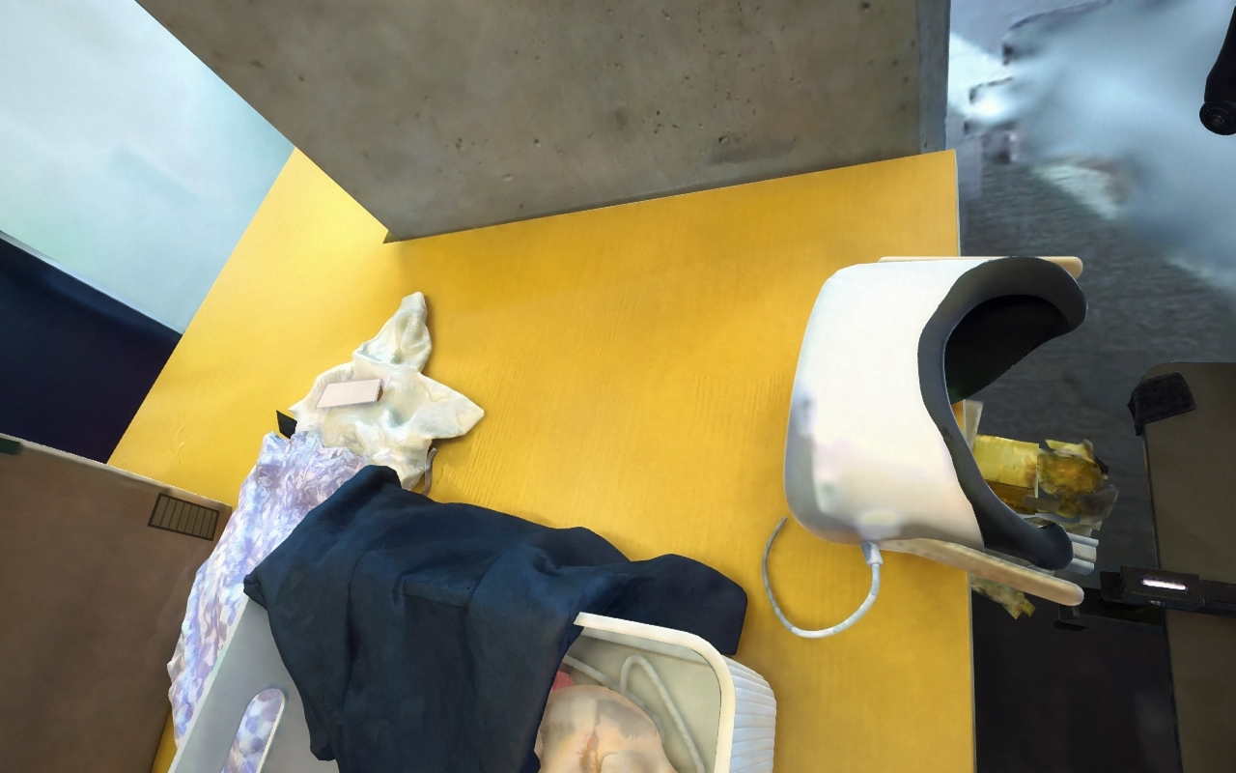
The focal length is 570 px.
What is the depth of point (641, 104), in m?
0.57
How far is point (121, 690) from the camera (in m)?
0.61
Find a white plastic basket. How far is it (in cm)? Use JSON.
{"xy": [744, 722], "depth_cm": 30.0}
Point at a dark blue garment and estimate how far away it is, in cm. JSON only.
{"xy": [481, 622], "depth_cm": 33.6}
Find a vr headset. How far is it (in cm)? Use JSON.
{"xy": [911, 362], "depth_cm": 30.6}
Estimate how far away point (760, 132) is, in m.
0.57
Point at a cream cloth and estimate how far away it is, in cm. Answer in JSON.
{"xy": [393, 364], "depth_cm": 71.8}
